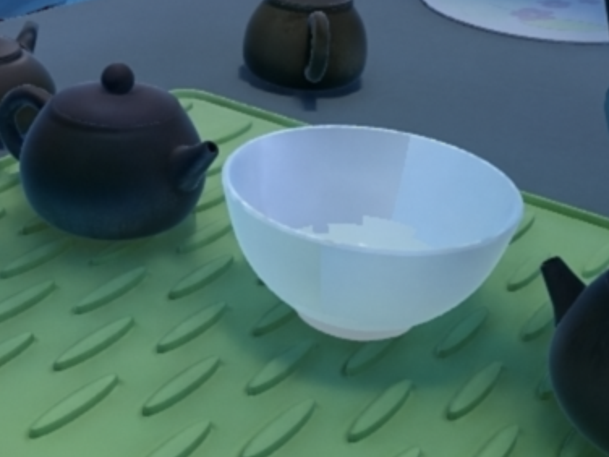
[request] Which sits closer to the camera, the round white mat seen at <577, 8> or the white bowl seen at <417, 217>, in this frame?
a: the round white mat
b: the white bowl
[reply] b: the white bowl
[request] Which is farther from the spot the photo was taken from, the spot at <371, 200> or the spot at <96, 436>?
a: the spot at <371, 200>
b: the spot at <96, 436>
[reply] a: the spot at <371, 200>
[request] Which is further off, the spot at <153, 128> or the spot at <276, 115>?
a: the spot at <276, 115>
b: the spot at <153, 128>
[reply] a: the spot at <276, 115>
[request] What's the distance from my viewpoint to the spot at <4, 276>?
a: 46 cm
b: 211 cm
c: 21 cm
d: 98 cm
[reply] a: 46 cm
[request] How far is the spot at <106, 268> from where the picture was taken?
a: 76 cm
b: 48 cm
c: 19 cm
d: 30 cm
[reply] b: 48 cm
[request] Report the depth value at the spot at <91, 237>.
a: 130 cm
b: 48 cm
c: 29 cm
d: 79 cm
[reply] b: 48 cm
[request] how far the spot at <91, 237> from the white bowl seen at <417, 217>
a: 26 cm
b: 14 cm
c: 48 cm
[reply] b: 14 cm
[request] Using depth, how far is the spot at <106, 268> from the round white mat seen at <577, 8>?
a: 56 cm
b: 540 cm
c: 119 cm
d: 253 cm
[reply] a: 56 cm
